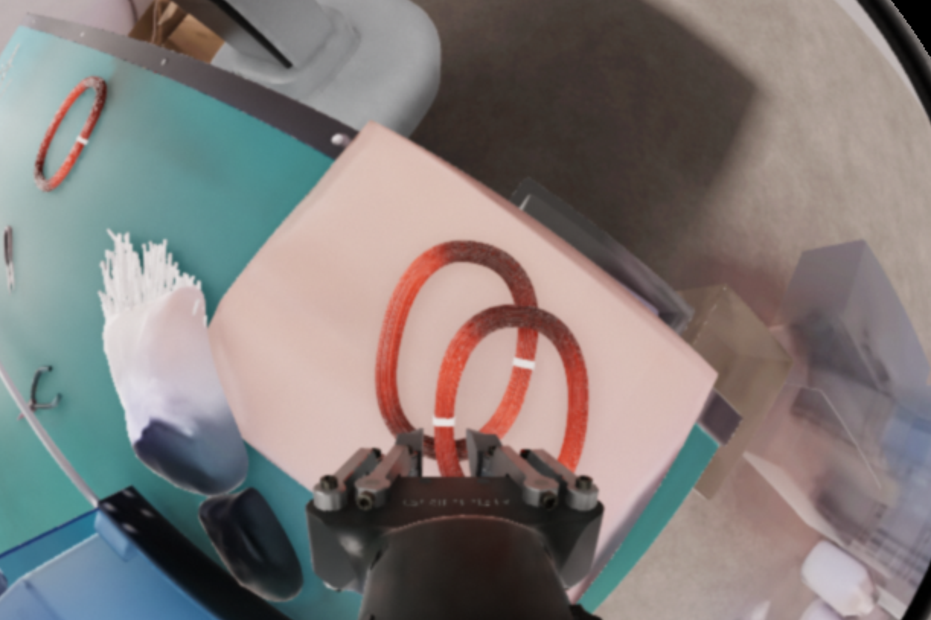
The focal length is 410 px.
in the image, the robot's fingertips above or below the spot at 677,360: below
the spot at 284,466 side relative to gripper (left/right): left
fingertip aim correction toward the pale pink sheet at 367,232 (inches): left: 2.0 / up: 4.8
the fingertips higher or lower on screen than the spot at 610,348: lower
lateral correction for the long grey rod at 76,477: left
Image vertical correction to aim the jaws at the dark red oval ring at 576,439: down
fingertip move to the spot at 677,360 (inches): right: 6.8 / up: 1.5 / forward: 1.4
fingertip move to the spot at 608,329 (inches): right: 4.5 / up: 2.2 / forward: 1.6
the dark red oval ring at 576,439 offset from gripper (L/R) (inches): right: 3.6
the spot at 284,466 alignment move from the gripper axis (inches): left: 4.7 / down: 1.9
